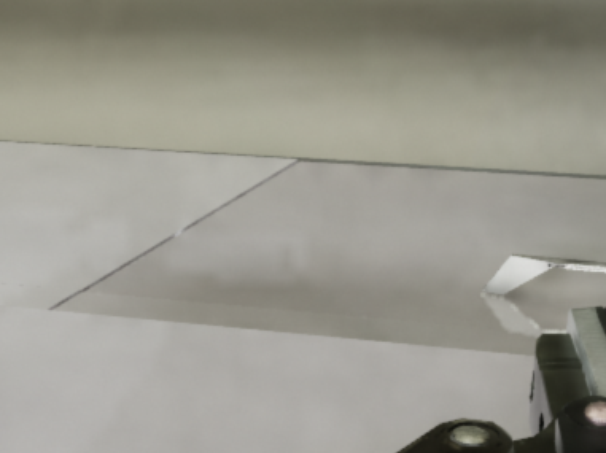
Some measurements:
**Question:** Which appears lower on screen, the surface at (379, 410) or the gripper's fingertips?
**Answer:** the surface at (379, 410)

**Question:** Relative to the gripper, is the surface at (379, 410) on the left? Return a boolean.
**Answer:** true

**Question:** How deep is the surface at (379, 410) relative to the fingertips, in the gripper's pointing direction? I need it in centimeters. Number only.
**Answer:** 8.8

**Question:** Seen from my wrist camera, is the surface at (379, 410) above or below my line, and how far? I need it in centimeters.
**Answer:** down 6.4

